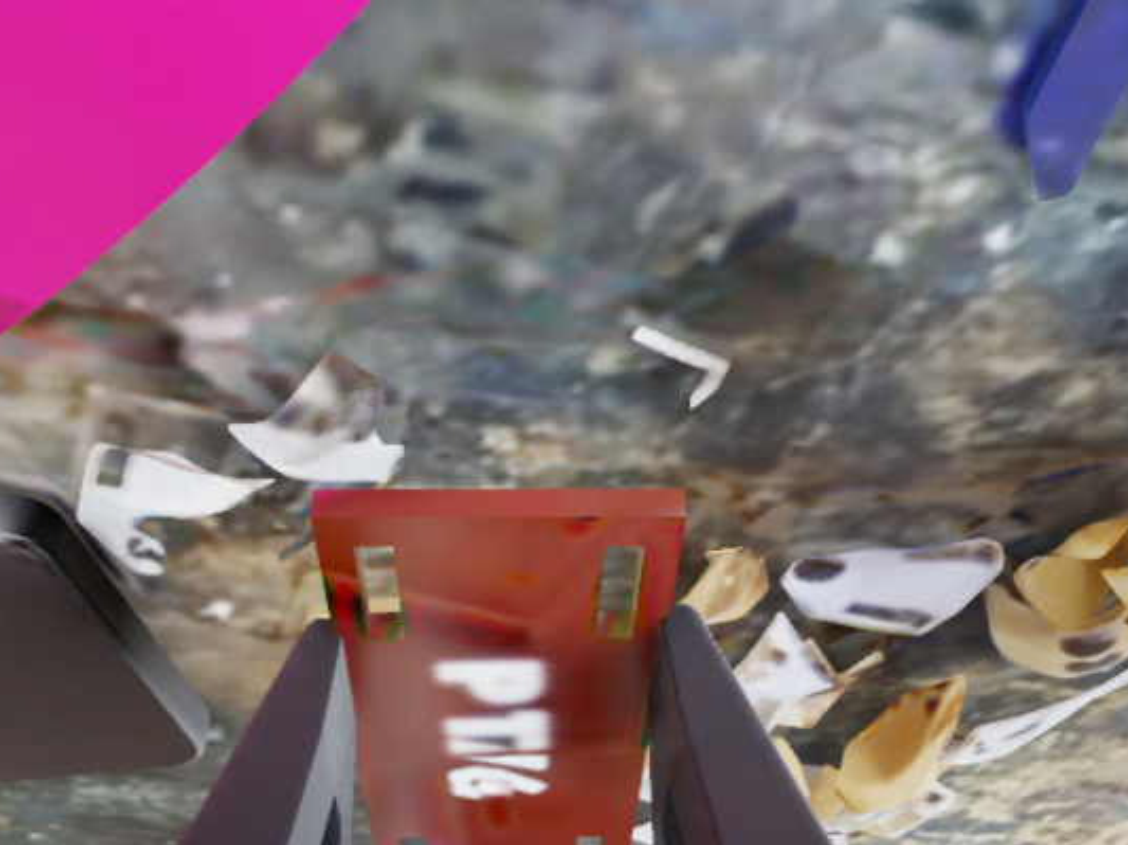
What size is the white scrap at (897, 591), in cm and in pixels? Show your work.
Actual size: about 3.0 cm
Opposite edges: (795, 601), (992, 582)
Size in pixels = sqrt((992 - 795)^2 + (601 - 582)^2) = 198 px
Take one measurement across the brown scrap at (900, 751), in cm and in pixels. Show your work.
Actual size: about 2.7 cm
Opposite edges: (838, 798), (960, 708)
Size in pixels = sqrt((960 - 838)^2 + (798 - 708)^2) = 152 px
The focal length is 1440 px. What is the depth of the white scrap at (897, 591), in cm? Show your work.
Distance = focal length * actual size / size in pixels = 1440 * 3.0 / 198 = 21.8 cm
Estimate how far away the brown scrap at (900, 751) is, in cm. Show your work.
Distance = focal length * actual size / size in pixels = 1440 * 2.7 / 152 = 25.6 cm
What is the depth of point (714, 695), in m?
0.109
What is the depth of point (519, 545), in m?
0.112
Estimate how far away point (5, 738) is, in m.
0.262
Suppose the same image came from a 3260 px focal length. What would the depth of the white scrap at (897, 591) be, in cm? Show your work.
Distance = focal length * actual size / size in pixels = 3260 * 3.0 / 198 = 49.4 cm
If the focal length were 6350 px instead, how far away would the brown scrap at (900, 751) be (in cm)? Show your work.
Distance = focal length * actual size / size in pixels = 6350 * 2.7 / 152 = 112.8 cm
